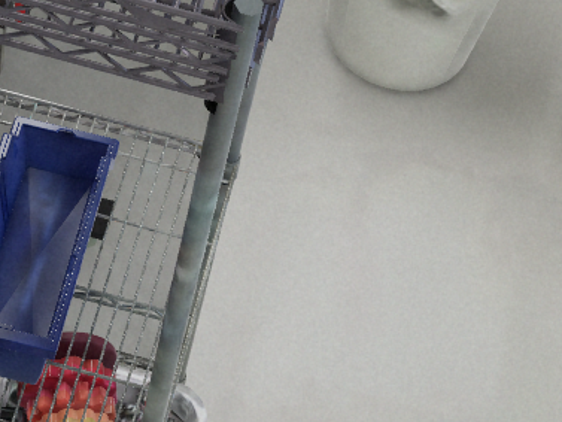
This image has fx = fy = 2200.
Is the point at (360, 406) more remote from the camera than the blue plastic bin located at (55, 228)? Yes.
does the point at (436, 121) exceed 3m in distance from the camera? Yes.
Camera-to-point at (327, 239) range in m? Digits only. 3.74
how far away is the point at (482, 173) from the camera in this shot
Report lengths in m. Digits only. 3.87
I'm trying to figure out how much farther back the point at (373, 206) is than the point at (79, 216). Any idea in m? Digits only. 0.97
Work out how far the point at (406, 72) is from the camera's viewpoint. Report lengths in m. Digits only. 3.89
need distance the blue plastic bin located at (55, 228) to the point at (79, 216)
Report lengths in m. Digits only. 0.04
